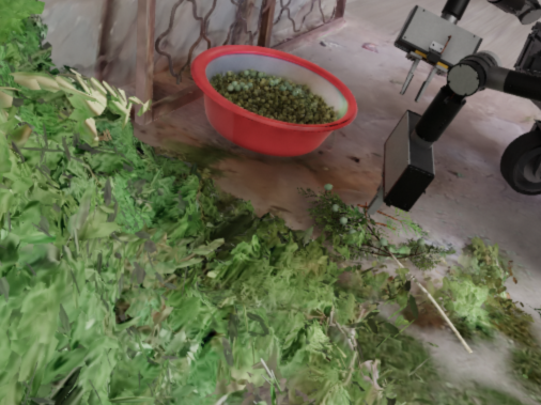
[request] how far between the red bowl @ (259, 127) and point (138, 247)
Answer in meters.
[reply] around 0.634 metres
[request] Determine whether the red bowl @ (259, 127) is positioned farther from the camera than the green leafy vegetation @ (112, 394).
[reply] yes
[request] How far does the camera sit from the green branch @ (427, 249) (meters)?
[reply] around 1.267 metres
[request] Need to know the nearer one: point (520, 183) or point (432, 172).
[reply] point (432, 172)
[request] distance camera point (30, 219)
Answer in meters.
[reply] around 0.606 metres
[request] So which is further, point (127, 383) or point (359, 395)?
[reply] point (359, 395)
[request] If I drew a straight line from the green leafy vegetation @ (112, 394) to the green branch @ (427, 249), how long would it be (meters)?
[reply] around 0.752 metres
